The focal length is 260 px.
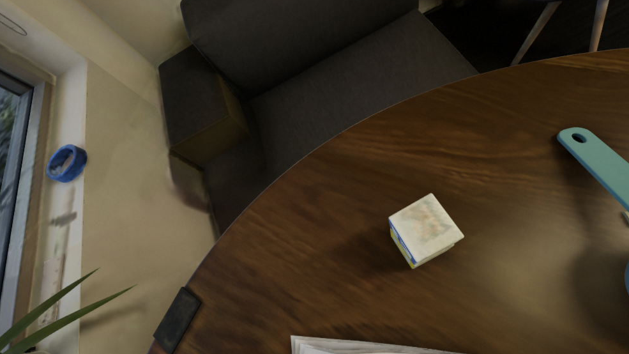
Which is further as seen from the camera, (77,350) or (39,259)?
(39,259)

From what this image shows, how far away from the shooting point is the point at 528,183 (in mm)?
194

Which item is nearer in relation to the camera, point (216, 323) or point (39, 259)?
point (216, 323)

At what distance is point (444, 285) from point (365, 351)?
7.2 centimetres

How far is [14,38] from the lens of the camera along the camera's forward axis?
0.77 metres

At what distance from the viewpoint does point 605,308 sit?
15.8 cm

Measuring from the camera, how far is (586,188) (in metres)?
0.18

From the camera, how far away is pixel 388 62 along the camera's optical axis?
1076mm

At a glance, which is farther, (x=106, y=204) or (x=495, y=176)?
(x=106, y=204)

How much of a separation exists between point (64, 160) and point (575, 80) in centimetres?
101.5

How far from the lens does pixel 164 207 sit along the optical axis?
0.89 m

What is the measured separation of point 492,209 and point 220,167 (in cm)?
107.6

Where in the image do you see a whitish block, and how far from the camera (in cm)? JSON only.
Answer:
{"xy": [414, 227], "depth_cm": 15.0}

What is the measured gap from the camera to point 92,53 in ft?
3.01

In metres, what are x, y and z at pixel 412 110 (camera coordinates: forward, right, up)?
(0.243, 0.091, 0.061)

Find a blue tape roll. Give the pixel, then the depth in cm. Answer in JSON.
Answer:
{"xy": [78, 153], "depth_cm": 67.1}

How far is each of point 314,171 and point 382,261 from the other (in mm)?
100

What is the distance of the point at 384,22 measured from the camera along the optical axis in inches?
44.93

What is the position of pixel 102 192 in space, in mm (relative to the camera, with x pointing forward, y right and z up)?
(698, -565, -40)
